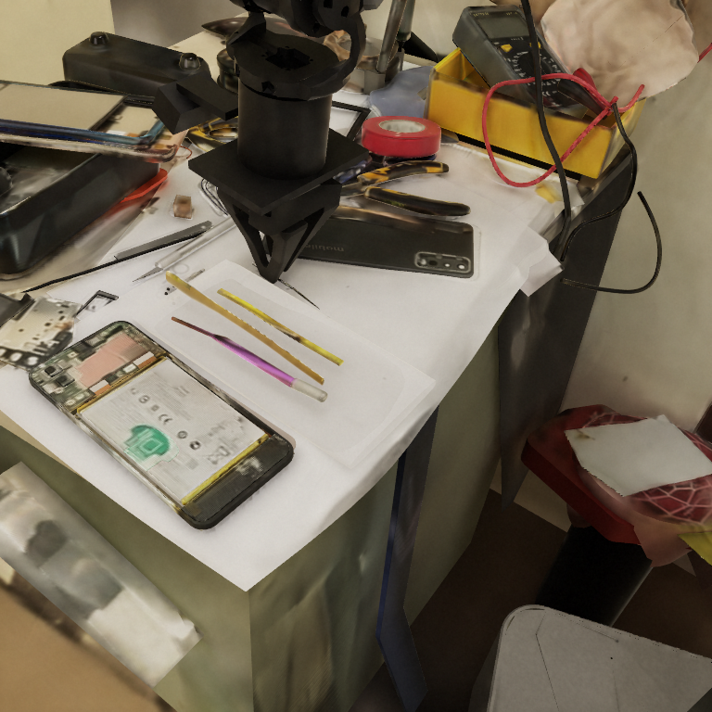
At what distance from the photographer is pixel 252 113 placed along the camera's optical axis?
439 mm

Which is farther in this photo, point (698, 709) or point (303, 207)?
point (698, 709)

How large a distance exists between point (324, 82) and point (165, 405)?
0.684 feet

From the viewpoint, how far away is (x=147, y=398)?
44.8cm

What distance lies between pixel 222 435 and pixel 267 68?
21.3 cm

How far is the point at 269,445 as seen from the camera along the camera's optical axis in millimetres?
431

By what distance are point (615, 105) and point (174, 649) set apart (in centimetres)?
56.8

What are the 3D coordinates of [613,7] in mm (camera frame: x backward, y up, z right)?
(-679, 318, 235)

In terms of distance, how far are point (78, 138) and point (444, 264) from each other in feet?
0.957

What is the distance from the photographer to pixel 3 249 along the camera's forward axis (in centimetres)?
50.6

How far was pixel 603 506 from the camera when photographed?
925mm

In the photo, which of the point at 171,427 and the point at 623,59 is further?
the point at 623,59

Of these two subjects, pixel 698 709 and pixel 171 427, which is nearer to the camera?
pixel 171 427

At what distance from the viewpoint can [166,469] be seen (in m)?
0.412

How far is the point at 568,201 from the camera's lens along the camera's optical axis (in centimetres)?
64.5

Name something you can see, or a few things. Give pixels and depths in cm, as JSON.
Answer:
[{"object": "gold tweezers", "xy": [181, 284], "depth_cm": 50.5}, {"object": "opened smartphone", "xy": [96, 352], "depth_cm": 47.4}, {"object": "white card", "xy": [618, 463], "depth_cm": 94.9}]

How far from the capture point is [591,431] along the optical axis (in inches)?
38.80

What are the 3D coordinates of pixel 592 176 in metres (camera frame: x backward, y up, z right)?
(-0.664, 0.160, 0.212)
